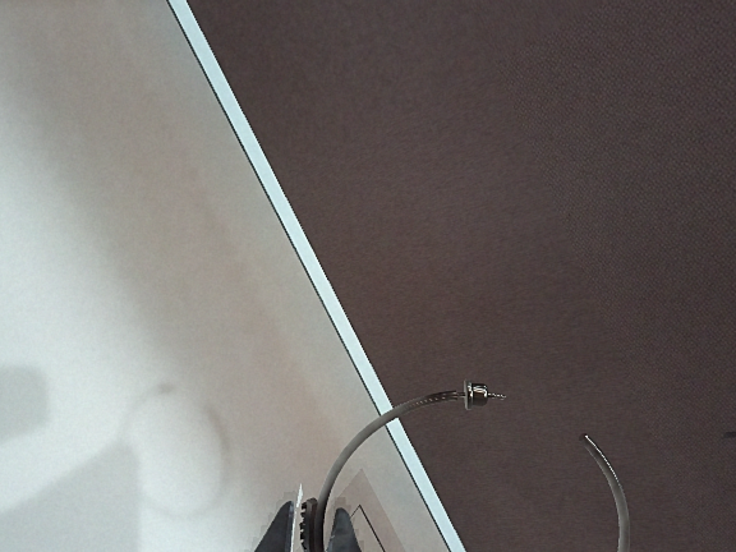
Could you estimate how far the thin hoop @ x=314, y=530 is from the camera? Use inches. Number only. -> 4.1
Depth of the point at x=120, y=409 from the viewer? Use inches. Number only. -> 9.6
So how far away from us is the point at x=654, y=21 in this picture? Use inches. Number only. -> 8.1
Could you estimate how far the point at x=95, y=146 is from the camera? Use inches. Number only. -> 10.4
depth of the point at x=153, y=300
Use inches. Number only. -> 10.5
